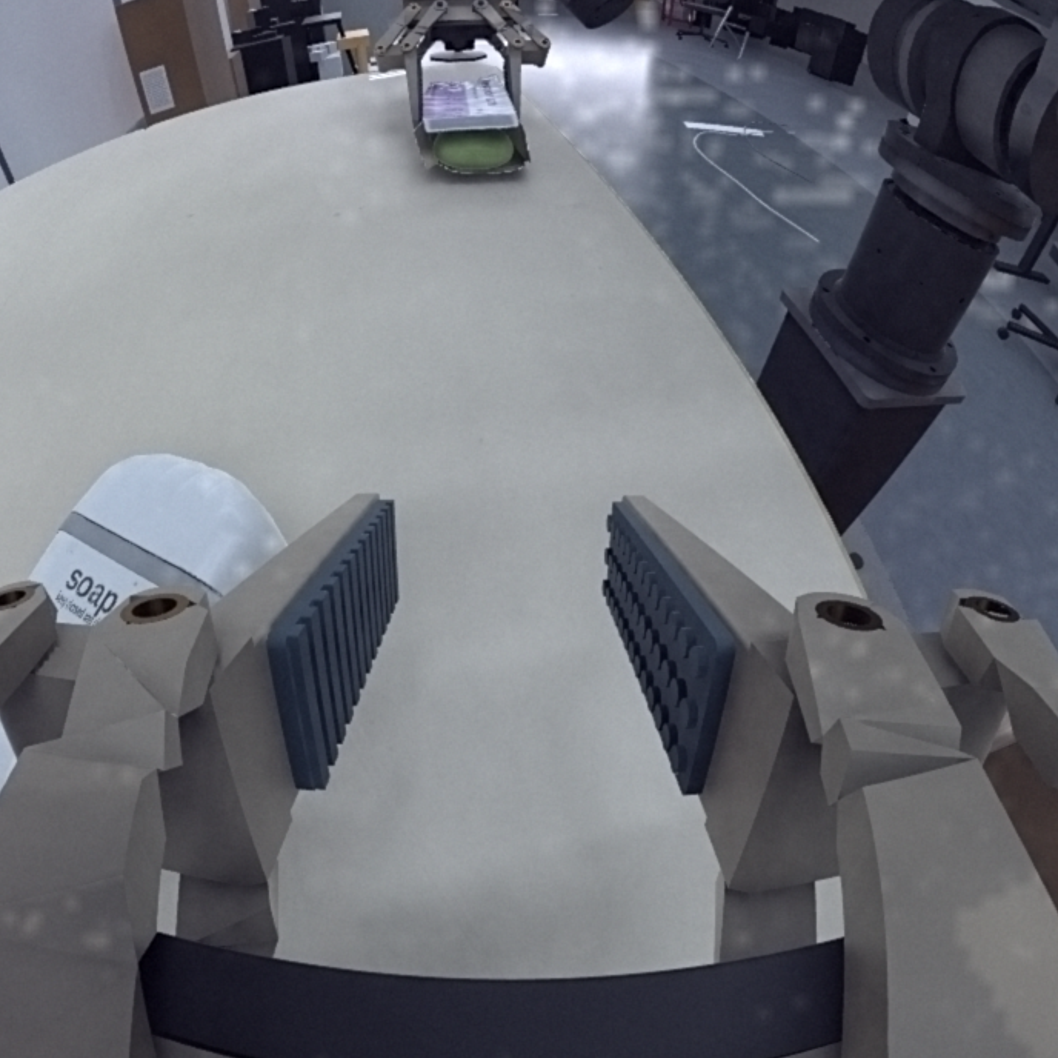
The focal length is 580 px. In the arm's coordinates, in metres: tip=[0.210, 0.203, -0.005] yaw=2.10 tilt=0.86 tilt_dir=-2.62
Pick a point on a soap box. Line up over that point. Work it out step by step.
Soap box: pixel (485, 111)
Going straight down, the gripper lands at: (496, 657)
Error right in the image ≈ -0.009 m
Error up in the image ≈ 0.318 m
Image right, in the arm's axes = (cos(yaw), sin(yaw)) = (cos(2.10), sin(2.10)) = (-0.505, 0.863)
Image up, in the arm's axes = (-sin(yaw), cos(yaw)) = (-0.863, -0.505)
Move = error right · image right + error up · image up = -0.009 · (-0.505, 0.863) + 0.318 · (-0.863, -0.505) = (-0.270, -0.168) m
Target = tip + move = (0.210, 0.203) + (-0.270, -0.168) = (-0.060, 0.035) m
Distance to move = √((-0.270)² + (-0.168)²) = 0.318 m
Lined up to begin with (within 0.02 m)? 0.318 ≥ 0.02, so no
